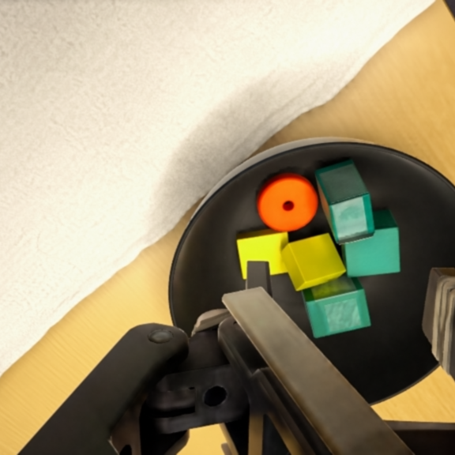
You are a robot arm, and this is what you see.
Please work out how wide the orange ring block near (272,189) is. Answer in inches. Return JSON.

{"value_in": 1.4}

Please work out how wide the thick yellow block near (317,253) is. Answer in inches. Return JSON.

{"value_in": 1.3}

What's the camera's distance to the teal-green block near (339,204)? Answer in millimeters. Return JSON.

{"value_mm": 294}

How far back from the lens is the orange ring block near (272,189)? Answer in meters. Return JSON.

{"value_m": 0.321}

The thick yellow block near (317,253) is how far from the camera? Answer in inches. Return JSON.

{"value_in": 12.9}

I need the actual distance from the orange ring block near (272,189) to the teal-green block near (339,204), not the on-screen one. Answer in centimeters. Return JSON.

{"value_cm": 4.4}

